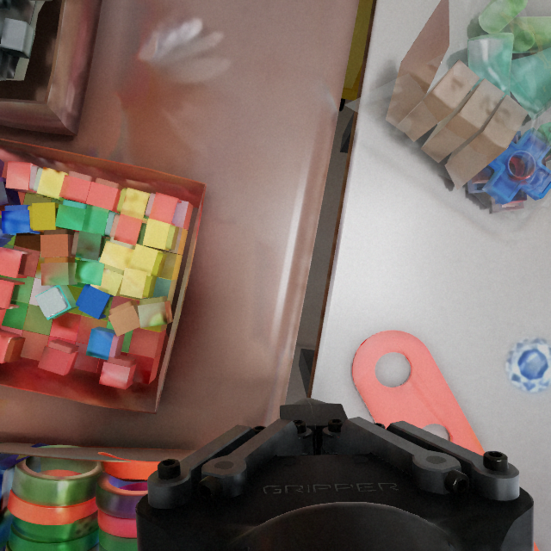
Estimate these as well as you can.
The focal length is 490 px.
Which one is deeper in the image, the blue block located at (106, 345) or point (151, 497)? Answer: the blue block located at (106, 345)
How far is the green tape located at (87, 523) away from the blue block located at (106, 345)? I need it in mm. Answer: 96 millimeters
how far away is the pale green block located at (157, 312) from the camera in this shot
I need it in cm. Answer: 27.1 centimeters
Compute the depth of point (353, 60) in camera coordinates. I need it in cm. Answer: 81.3 centimeters
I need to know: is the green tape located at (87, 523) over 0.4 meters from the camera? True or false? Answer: false
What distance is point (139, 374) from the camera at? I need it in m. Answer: 0.283 meters
